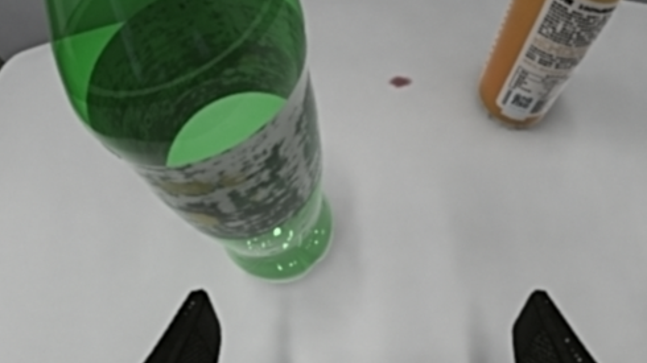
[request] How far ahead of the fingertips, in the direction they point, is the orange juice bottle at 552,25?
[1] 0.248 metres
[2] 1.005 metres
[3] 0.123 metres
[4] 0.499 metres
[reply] [3] 0.123 metres
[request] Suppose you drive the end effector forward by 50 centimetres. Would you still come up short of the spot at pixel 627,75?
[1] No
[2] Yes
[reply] [1] No
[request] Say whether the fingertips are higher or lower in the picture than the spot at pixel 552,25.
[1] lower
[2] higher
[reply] [1] lower
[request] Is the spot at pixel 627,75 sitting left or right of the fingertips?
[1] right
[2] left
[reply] [1] right
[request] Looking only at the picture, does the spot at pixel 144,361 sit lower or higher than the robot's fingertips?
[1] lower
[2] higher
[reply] [1] lower
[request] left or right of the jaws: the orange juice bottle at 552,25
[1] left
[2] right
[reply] [2] right
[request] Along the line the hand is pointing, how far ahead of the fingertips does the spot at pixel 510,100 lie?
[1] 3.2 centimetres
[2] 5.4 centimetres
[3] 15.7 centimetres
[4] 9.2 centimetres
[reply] [3] 15.7 centimetres
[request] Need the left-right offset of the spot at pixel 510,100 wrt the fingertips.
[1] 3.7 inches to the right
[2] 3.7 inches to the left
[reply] [1] 3.7 inches to the right
